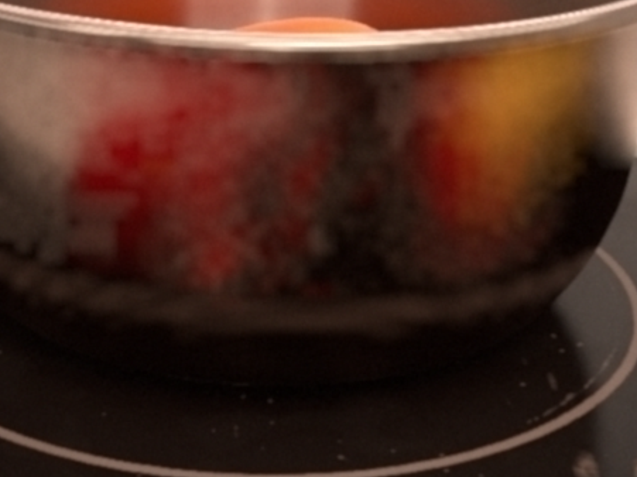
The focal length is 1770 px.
### What's the distance from my viewpoint to pixel (x=390, y=61), in millimeters?
191 millimetres

### Give the depth of pixel (x=54, y=182) relative to the camera. Use millimeters.
208 millimetres

### Guess how far pixel (x=462, y=160) is from the lens. Use millimeters.
205 millimetres

### If I drew a straight line from pixel (x=390, y=61) to pixel (x=377, y=83), how long would it be, in millimeters?
5 millimetres

### In this picture, how far from the camera is pixel (x=359, y=155), in millimeters?
200 millimetres

### how far behind pixel (x=377, y=83), depth-wise, is pixel (x=569, y=345), in millimeters?
48 millimetres

### what is distance of pixel (x=441, y=466) to the camera
Use millimeters.
212 millimetres

